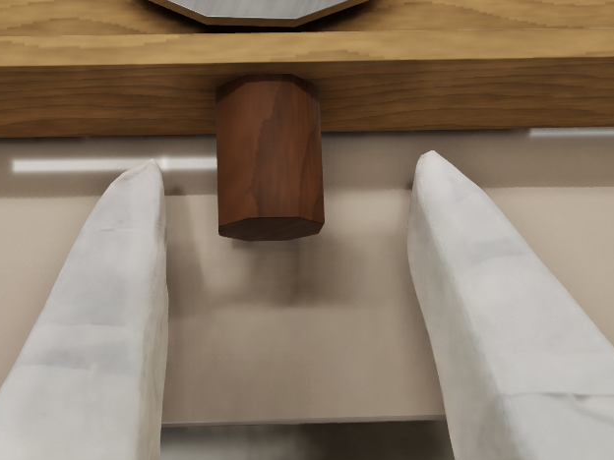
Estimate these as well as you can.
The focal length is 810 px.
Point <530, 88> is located 4.4 cm from the end effector's fingertips.
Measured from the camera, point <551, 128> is 15.0 cm away.
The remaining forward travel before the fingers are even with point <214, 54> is 0.6 cm.
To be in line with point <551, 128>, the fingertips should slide 5.3 cm to the right.
